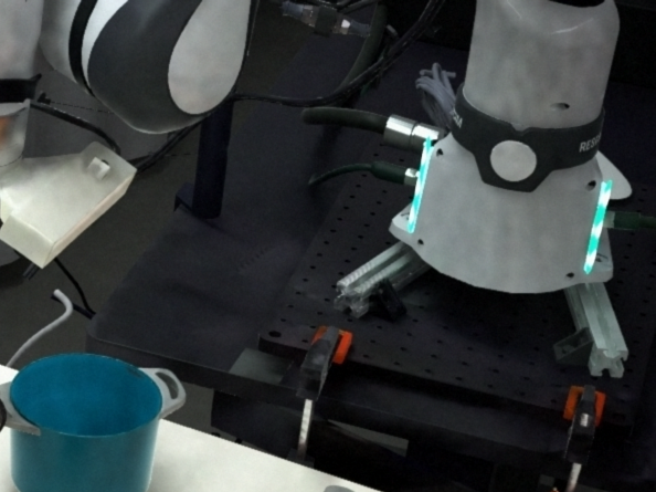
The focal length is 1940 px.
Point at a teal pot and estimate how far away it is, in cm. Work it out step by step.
Position in the image: (67, 430)
Opposite edges: (10, 452), (171, 413)
Size in pixels = sqrt((171 - 10)^2 + (452 - 413)^2) = 166 px
Actual size: about 12.3 cm
Depth = focal length * actual size / size in pixels = 1940 * 12.3 / 166 = 143.7 cm
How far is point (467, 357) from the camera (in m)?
1.576
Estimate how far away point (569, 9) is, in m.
1.475
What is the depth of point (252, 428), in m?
1.574
